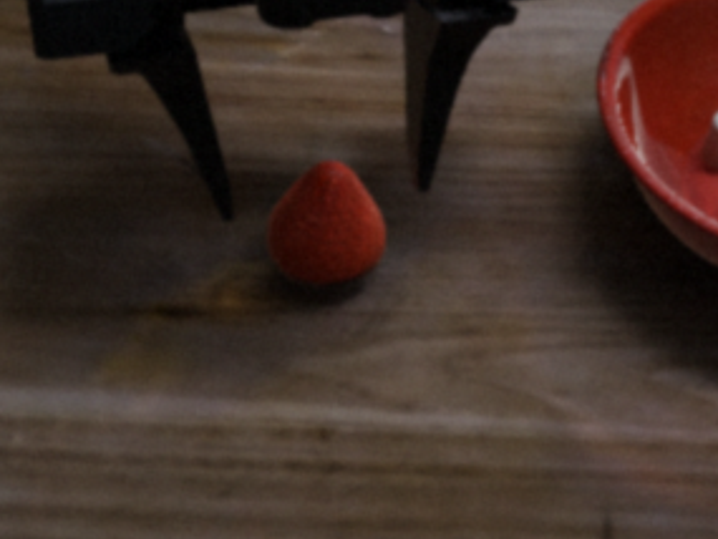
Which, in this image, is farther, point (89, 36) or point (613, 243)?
point (613, 243)

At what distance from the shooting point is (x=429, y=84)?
502 millimetres

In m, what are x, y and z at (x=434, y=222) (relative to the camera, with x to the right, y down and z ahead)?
(0.030, -0.018, 0.557)

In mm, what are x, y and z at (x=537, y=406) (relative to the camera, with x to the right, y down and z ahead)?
(63, 48, 502)

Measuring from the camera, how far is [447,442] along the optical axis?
492mm

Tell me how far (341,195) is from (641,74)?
141 mm

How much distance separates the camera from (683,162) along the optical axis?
0.570m

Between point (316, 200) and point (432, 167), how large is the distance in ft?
0.155

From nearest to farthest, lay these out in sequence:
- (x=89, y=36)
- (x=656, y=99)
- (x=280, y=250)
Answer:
(x=89, y=36) → (x=280, y=250) → (x=656, y=99)

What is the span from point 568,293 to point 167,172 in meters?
0.168

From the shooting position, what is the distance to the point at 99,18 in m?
0.454

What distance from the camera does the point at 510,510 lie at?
476 millimetres

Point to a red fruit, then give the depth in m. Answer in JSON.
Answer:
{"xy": [331, 238], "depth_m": 0.509}

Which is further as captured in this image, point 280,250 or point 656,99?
point 656,99

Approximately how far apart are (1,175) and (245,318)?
0.124m

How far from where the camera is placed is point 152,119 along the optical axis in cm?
59.1

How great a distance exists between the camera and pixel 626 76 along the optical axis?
21.48 inches

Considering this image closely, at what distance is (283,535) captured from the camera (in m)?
0.469
